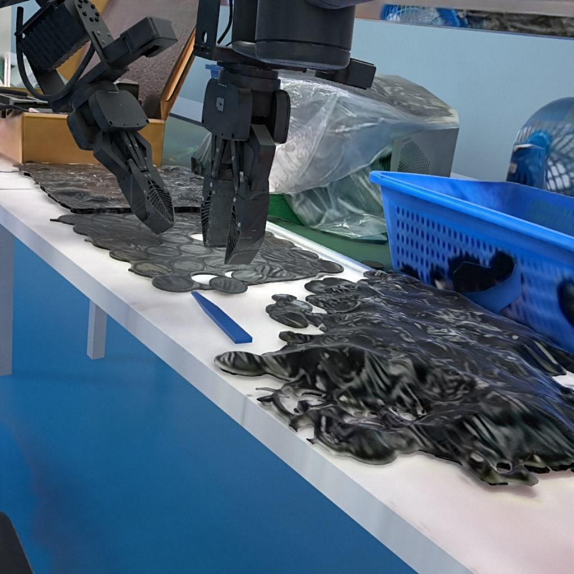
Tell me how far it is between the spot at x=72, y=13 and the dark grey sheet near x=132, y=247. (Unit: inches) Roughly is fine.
10 inches
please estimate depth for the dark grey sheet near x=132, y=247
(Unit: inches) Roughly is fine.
30 inches
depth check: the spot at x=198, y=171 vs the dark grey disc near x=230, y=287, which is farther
the spot at x=198, y=171
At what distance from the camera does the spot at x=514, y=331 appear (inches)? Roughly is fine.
25 inches
